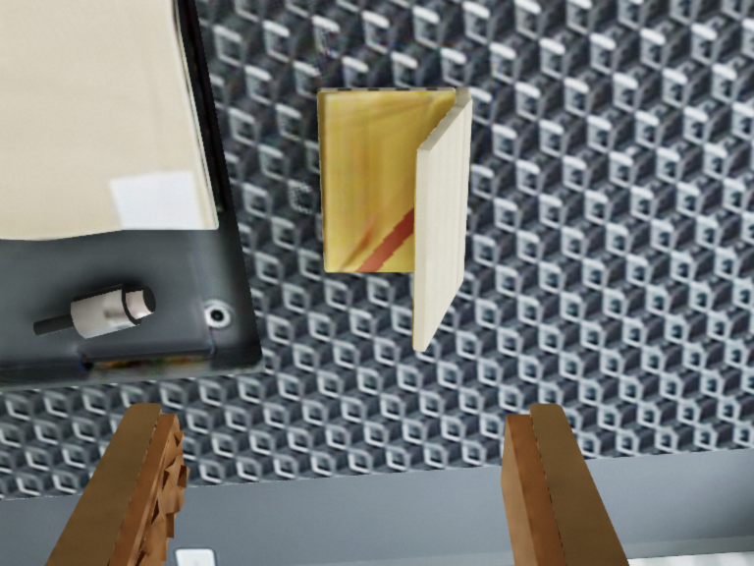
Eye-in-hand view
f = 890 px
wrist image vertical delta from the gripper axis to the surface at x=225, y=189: Up: 0.5 cm
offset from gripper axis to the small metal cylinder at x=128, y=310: Left: 4.8 cm, down: 1.9 cm
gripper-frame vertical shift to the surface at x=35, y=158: Up: 1.6 cm
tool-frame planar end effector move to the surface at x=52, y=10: Left: 5.1 cm, up: 4.4 cm
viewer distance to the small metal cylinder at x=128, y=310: 18.7 cm
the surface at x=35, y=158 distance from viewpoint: 16.7 cm
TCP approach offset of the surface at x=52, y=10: 6.2 cm
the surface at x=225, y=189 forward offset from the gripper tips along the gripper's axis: 7.4 cm
